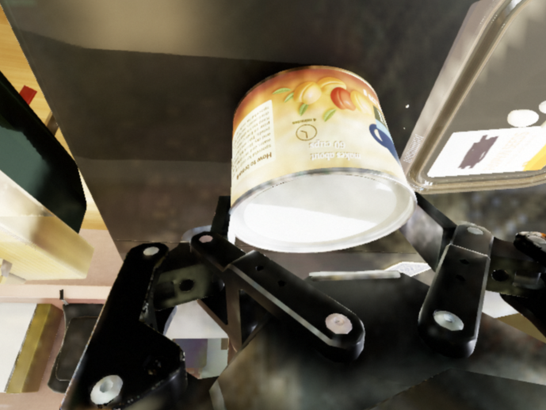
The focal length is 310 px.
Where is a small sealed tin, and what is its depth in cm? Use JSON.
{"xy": [274, 142], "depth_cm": 12.7}
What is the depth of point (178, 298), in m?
0.109
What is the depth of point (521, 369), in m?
0.066
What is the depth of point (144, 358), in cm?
6.8
